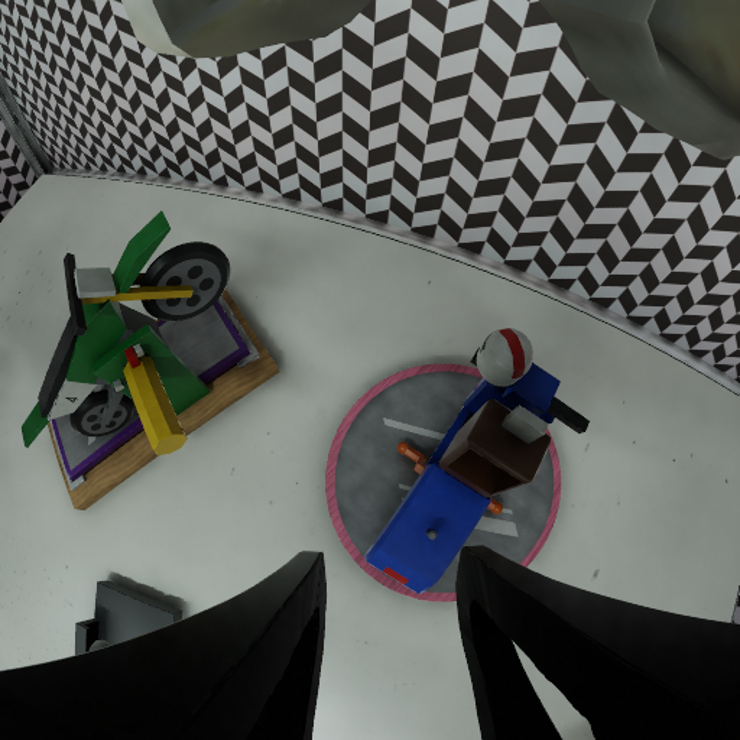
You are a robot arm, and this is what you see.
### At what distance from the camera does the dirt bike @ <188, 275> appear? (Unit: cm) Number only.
17.6

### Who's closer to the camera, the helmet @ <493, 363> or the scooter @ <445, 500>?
helmet

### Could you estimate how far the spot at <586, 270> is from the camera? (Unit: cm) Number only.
31.3

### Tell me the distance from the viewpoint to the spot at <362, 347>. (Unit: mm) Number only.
288

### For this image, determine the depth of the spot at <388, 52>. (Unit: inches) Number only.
8.0

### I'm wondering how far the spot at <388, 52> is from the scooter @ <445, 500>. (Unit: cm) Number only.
30.0

